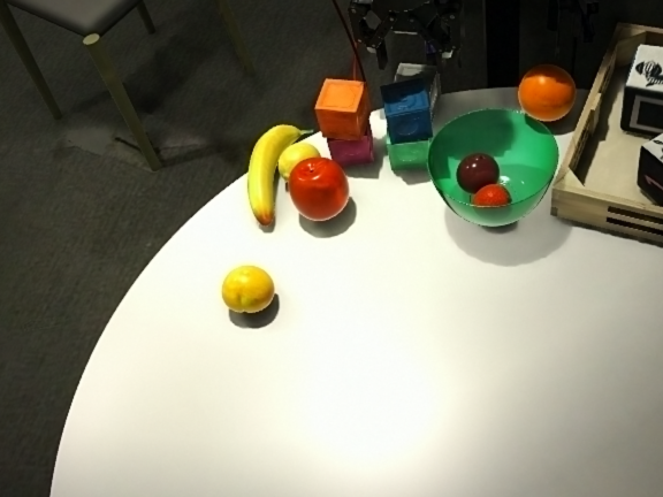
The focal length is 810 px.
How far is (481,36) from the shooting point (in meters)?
2.29

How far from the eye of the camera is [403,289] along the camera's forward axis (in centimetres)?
95.8

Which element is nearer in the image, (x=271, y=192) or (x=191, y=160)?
(x=271, y=192)

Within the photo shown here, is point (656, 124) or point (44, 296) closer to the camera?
point (656, 124)

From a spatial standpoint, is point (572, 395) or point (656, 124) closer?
point (572, 395)

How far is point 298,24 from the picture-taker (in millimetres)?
2468

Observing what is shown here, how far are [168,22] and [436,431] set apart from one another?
81.49 inches

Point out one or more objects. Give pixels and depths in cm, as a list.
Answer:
- side chair [73, 18]: 191.9 cm
- orange block [332, 109]: 100.2 cm
- yellow banana [257, 175]: 105.4 cm
- orange fruit [538, 96]: 102.2 cm

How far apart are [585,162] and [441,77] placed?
49.67 inches

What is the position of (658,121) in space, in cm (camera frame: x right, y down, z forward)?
(40.3, -15.7, 98.8)

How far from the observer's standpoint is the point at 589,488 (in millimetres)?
785

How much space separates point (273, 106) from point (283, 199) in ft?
4.10

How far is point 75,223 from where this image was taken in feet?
7.03

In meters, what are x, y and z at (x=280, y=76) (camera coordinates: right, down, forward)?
(-0.148, -0.498, 2.343)

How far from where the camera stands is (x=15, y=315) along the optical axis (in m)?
2.00

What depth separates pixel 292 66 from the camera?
236.0 cm

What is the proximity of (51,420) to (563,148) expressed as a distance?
4.270 ft

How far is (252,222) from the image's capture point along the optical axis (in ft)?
3.48
